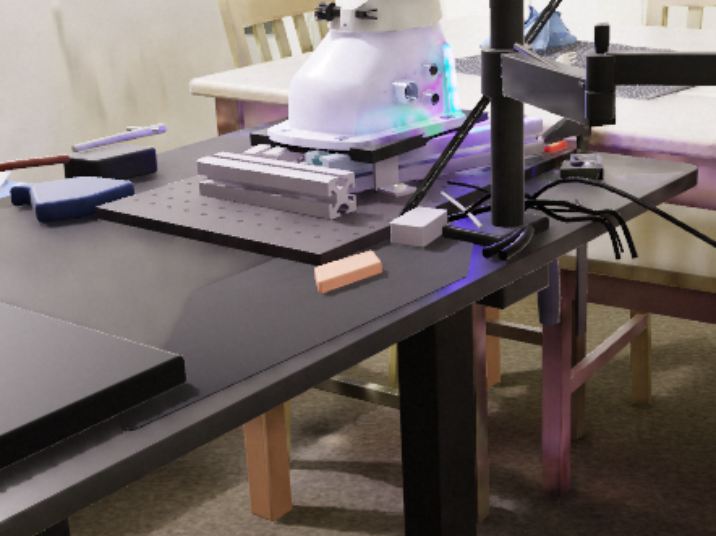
The surface at (370,389) lies at roughly 2.20 metres from the camera.
The image puts the surface at (634,91) at a depth of 1.71 metres.
The estimated depth of the surface at (493,345) from the camera is 2.64 metres.
